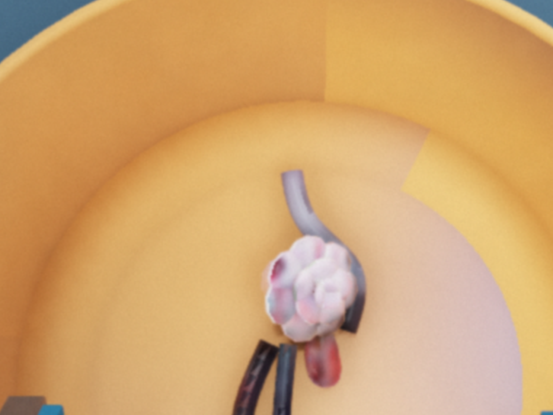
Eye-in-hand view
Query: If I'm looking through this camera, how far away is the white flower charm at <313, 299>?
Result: ~24.0 centimeters
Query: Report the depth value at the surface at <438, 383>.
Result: ~25.3 centimeters
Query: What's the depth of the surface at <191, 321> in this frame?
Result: ~25.8 centimeters
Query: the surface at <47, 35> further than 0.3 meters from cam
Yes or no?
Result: no
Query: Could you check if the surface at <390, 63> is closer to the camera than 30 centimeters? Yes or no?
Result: yes
